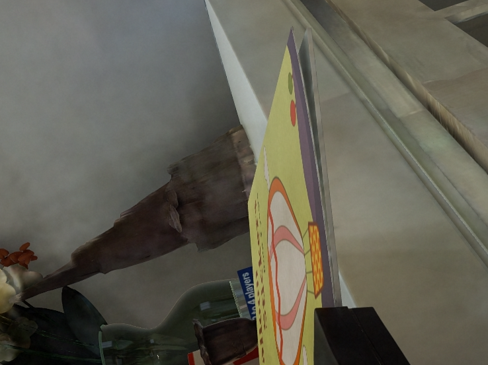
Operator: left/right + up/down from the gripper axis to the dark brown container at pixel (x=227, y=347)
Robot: The alignment correction needed for the dark brown container at pixel (x=227, y=347) in the tool frame is 0.9 cm left and 13.1 cm down.
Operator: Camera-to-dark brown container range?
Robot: The camera is 48.3 cm from the dark brown container.
